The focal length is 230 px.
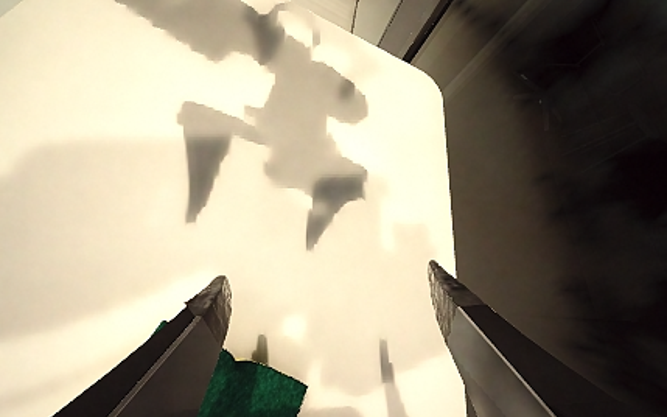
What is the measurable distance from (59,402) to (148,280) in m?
0.07

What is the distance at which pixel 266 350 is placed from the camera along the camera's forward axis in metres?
0.18

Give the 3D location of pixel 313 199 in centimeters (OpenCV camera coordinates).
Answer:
(-1.7, -0.8, 23.6)

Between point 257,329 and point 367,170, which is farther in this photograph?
point 367,170

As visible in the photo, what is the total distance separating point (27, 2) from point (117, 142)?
145 mm

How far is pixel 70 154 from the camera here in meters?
0.19

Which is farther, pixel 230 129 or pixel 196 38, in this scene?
pixel 196 38

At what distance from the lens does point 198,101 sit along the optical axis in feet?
0.76

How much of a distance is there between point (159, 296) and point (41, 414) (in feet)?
0.23

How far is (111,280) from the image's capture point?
0.17 m

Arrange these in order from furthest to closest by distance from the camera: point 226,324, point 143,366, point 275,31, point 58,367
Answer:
point 275,31 > point 58,367 > point 226,324 > point 143,366

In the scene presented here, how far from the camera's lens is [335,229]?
0.23 meters

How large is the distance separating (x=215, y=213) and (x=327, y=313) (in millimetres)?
127

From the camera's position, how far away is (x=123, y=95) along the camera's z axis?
0.698ft

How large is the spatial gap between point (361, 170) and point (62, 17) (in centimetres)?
29.4

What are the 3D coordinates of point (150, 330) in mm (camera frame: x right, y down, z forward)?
(-120, 82, 166)

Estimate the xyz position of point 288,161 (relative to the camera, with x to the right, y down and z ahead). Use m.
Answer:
(-0.043, -0.048, 0.242)

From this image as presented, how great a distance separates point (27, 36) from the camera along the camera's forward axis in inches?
8.08

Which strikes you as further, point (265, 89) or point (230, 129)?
point (265, 89)

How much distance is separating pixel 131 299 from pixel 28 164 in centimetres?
11.7

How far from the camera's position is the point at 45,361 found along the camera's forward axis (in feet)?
0.48

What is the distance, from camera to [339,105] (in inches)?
11.48

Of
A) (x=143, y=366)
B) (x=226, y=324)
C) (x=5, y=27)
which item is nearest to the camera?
(x=143, y=366)
